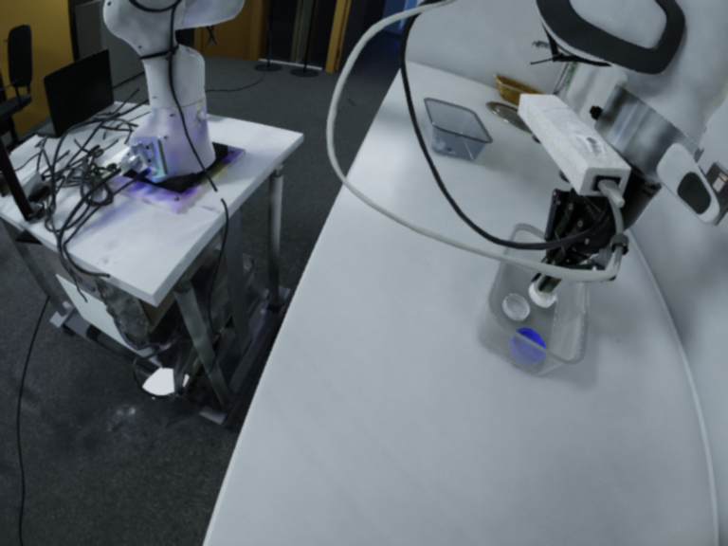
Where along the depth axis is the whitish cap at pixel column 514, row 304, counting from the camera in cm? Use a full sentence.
Relative to the camera, the whitish cap at pixel column 514, row 304 sits at a depth of 34.8 cm.

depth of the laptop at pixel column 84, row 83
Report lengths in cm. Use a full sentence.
The laptop at pixel column 84, row 83 sits 67.8 cm from the camera.

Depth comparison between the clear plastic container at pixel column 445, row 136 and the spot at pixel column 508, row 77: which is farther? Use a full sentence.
Of the clear plastic container at pixel column 445, row 136 and the spot at pixel column 508, row 77, the one sitting further away is the spot at pixel column 508, row 77.

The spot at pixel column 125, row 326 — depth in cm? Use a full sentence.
Looking through the camera, the spot at pixel column 125, row 326 is about 58.3 cm away.

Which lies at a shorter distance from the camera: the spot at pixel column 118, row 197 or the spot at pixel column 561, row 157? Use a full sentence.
Of the spot at pixel column 118, row 197 and the spot at pixel column 561, row 157, the one in front from the camera's view is the spot at pixel column 561, row 157.

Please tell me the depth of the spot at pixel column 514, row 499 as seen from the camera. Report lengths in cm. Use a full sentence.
The estimated depth of the spot at pixel column 514, row 499 from the camera is 21.1 cm.

